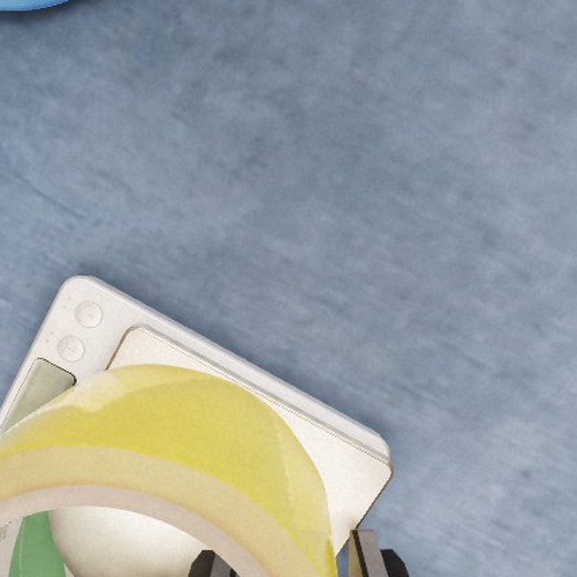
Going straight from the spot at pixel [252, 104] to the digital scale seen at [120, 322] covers 8 cm.
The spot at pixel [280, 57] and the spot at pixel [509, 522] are 19 cm apart.
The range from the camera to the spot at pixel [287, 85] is 14 cm.
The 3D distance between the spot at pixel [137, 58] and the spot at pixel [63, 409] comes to 11 cm.
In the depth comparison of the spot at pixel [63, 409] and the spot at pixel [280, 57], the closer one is the spot at pixel [63, 409].
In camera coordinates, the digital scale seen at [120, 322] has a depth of 14 cm.
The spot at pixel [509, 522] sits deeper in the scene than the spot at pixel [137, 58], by 3 cm.
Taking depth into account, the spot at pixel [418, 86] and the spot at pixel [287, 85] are 4 cm apart.
